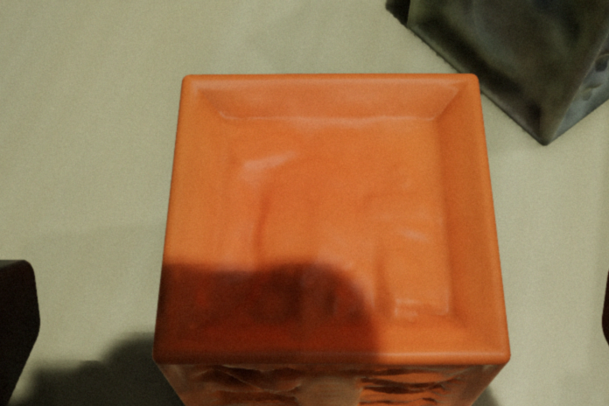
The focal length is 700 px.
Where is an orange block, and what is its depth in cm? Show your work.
Pixel: (375, 248)
Edges: (162, 253), (499, 253)
Span in pixels = 499 - 162 = 337 px
Physical span: about 5.3 cm
Distance from the camera = focal length * physical span / span in pixels = 700 * 5.3 / 337 = 11.0 cm
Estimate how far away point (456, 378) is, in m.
0.117
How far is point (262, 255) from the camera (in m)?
0.114
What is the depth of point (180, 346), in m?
0.104
